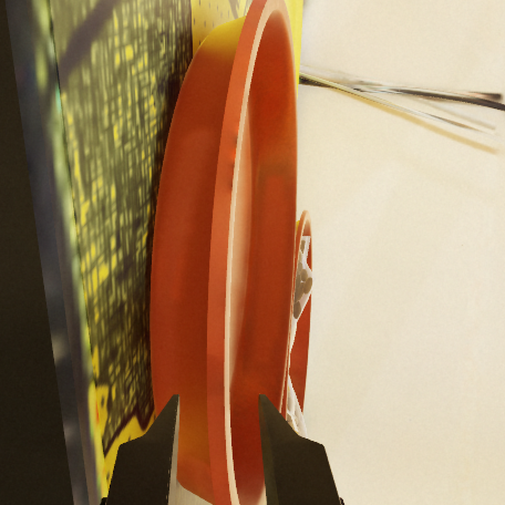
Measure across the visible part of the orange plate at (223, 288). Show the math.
Physical span ~ 18.1 cm
Edge pixels: (209, 502), (236, 18)
Span in the image = sqrt((236 - 209)**2 + (502 - 18)**2) = 485 px
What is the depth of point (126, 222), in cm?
18.2
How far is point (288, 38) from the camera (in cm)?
32.3
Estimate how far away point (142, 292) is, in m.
0.20
